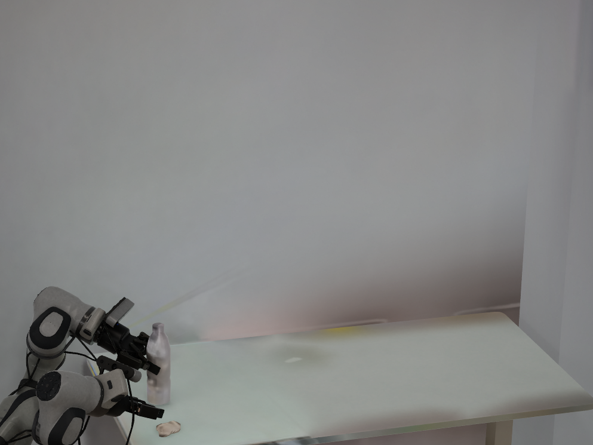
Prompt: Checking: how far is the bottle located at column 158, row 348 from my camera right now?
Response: approx. 13.7 feet

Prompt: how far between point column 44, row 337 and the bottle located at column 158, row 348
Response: approx. 0.9 feet

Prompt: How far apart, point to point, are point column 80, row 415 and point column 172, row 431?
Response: approx. 1.2 feet

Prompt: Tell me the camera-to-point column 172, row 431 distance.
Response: approx. 13.4 feet

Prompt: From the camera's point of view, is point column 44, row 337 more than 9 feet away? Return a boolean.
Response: true

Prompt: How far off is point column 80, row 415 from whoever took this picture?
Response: approx. 12.4 feet

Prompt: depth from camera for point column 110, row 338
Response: approx. 13.7 feet

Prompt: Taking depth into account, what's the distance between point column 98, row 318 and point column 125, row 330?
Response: approx. 0.3 feet

